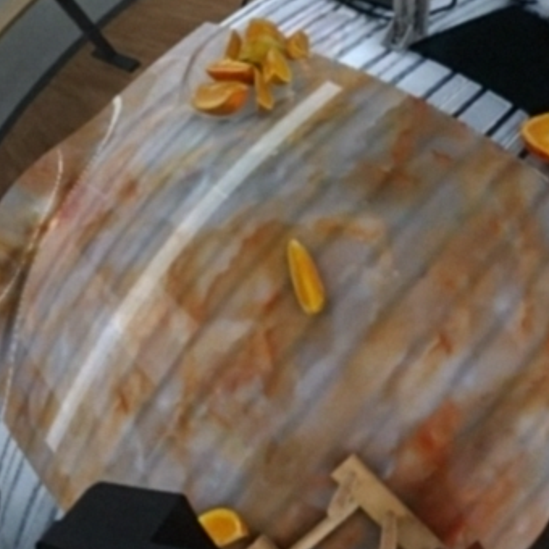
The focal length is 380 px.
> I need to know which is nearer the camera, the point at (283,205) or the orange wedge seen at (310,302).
the orange wedge seen at (310,302)
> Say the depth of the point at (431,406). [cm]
about 26.8 cm
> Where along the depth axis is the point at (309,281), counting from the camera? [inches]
about 12.0 in
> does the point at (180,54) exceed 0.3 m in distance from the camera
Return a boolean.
true
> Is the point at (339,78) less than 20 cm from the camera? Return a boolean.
false
